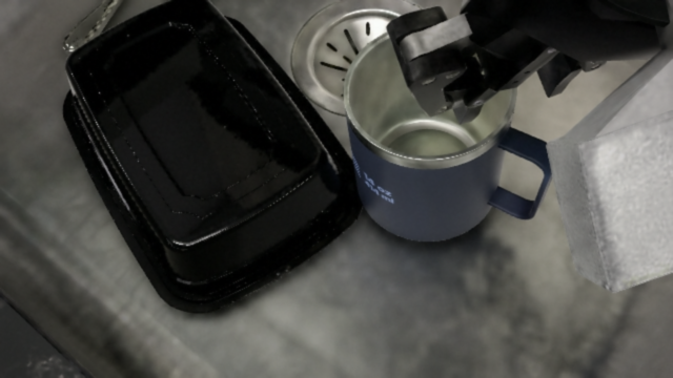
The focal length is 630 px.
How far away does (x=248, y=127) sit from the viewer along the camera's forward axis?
0.388 metres

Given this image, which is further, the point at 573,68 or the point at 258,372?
the point at 258,372

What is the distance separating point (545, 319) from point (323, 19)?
0.914ft

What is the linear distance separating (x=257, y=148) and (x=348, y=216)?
0.247 feet

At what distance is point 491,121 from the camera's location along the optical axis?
0.375 metres

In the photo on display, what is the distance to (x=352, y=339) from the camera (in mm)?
372

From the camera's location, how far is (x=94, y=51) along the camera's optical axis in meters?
0.424

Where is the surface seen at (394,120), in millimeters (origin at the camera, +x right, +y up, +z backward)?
(38, 45, -412)

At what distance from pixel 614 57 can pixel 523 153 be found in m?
0.116

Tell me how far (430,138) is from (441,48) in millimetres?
175

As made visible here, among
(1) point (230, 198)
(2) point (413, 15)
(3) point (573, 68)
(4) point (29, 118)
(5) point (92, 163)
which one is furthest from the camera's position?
(4) point (29, 118)

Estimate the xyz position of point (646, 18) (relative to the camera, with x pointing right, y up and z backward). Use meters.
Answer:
(0.078, 0.043, -0.160)

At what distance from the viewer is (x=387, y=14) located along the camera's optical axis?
1.621ft

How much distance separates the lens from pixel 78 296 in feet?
1.300

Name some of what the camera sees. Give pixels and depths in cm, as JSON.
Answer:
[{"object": "black container", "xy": [248, 162], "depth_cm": 37.6}]

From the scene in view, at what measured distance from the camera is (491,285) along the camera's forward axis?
0.379 metres

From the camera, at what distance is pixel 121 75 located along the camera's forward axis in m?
0.414

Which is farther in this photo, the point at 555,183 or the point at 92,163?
the point at 92,163
